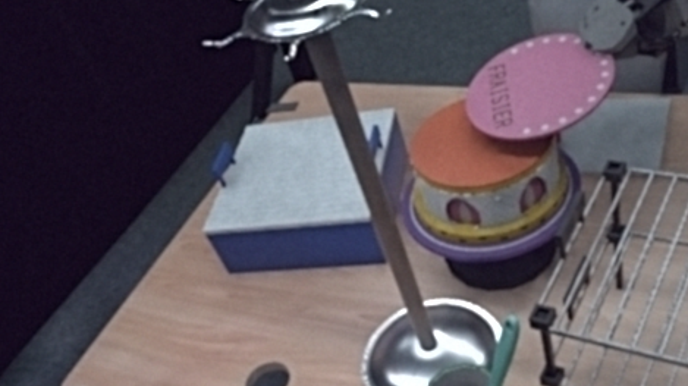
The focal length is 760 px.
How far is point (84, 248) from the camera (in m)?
1.924
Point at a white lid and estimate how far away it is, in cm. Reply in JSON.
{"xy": [294, 168], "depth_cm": 90.6}
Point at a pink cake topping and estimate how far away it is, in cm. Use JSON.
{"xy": [500, 96], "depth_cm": 72.1}
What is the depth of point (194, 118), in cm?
219.5
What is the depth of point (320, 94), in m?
1.143
